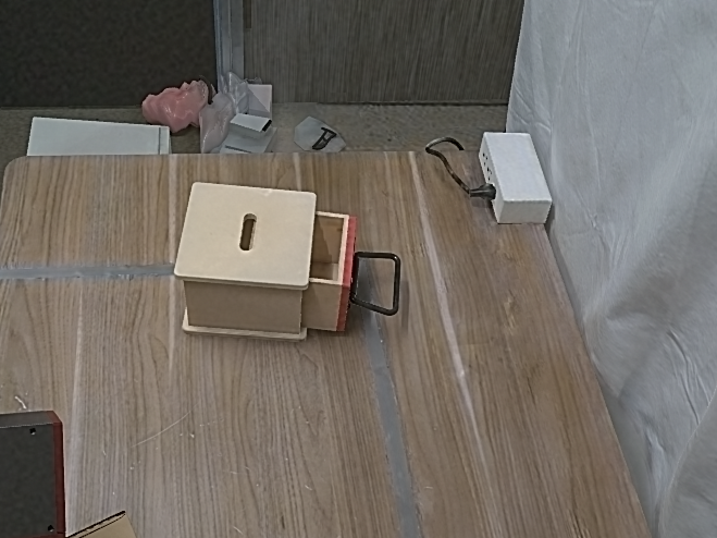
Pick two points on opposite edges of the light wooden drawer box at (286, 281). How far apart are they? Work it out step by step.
True size ≈ 18.3 cm
Endpoints: (282, 340), (294, 190)
Size in pixels = √((294 − 282)² + (340 − 190)²) = 150 px
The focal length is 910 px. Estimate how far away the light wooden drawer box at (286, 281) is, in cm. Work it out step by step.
Distance = focal length × true size / size in pixels = 910 × 18.3 / 150 = 111.0 cm
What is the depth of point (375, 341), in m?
1.123
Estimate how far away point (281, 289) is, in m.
1.037
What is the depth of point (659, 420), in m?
1.051
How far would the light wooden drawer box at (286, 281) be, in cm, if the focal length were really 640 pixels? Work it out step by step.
Distance = focal length × true size / size in pixels = 640 × 18.3 / 150 = 78.1 cm
